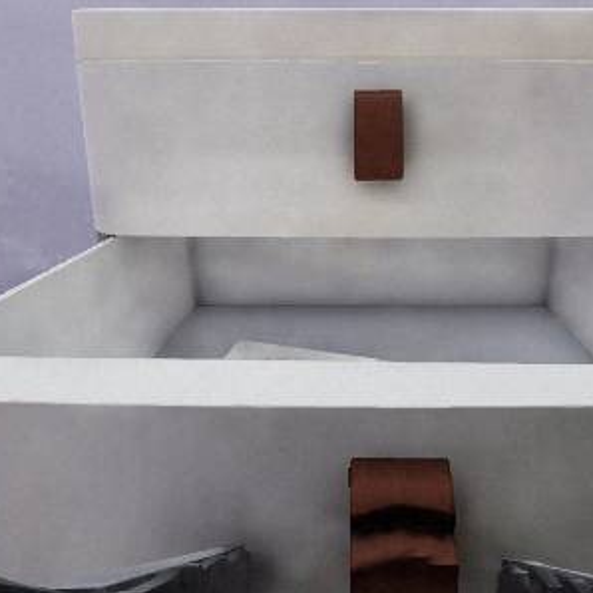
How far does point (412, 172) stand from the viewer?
0.17 metres

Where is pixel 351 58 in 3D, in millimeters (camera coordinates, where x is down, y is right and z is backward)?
(-99, 24, -150)

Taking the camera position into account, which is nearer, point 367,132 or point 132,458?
point 132,458

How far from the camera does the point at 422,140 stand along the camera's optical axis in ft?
0.52

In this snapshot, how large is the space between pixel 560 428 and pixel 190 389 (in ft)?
0.25

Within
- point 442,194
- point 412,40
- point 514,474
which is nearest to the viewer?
point 514,474

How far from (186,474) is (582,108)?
0.18m

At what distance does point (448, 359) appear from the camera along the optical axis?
220mm

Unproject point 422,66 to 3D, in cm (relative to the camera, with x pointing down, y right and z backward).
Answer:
(-9.6, 5.3, -14.6)

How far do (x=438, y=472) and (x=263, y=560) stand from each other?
0.139 ft

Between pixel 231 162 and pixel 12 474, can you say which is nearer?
pixel 12 474

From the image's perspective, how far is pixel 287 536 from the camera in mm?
106

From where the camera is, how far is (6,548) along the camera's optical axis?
0.12 m

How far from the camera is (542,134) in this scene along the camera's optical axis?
0.496 ft

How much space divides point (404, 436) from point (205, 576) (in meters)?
0.04

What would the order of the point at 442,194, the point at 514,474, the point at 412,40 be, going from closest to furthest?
the point at 514,474
the point at 412,40
the point at 442,194

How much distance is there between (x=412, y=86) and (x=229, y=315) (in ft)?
0.58

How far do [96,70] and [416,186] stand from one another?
0.14 metres

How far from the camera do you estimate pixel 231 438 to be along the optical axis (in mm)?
98

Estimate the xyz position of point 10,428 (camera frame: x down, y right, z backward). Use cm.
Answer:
(2.1, -5.4, -10.5)

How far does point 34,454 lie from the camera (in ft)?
0.35

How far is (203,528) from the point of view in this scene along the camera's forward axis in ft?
0.35

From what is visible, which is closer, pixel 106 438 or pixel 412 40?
pixel 106 438
